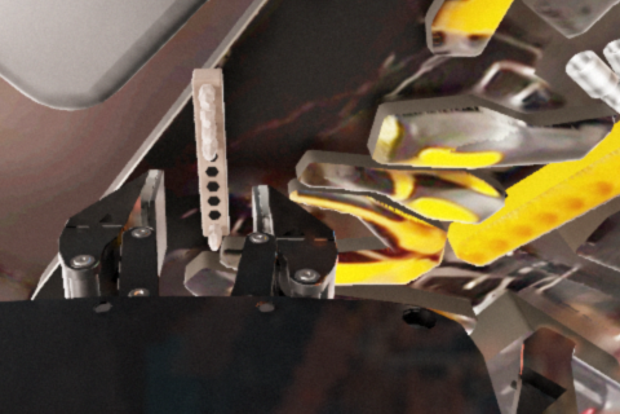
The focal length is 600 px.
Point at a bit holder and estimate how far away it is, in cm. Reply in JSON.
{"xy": [206, 150], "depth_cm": 24.3}
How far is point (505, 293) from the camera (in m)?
0.312
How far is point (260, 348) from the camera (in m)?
0.073
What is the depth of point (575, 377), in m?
0.297
